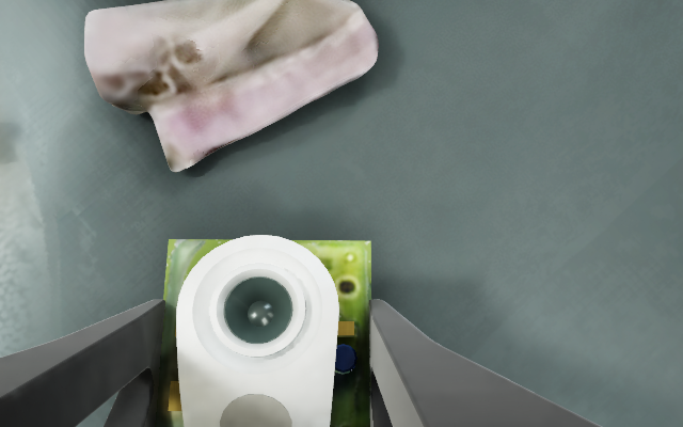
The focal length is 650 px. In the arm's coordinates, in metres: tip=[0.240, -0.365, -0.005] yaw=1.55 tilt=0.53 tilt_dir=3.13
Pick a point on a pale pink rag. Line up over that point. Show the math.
Pale pink rag: at (281, 49)
Spot straight below the gripper: (286, 316)
Gap right in the picture ~ -0.001 m
Gap up in the picture ~ 0.067 m
Picture right, in the arm's axes = (cos(yaw), sin(yaw)) = (cos(1.55), sin(1.55)) = (0.021, 1.000)
Picture up, in the arm's axes = (-sin(yaw), cos(yaw)) = (-1.000, 0.021)
Move = gap right * picture right + gap up * picture up = -0.001 * (0.021, 1.000) + 0.067 * (-1.000, 0.021) = (-0.067, 0.000) m
New position = tip + move = (0.240, -0.365) + (-0.067, 0.000) = (0.173, -0.365) m
Distance to move = sqrt((-0.067)**2 + 0.000**2) = 0.067 m
Lined up before moving (within 0.02 m)? 0.067 >= 0.02, so no
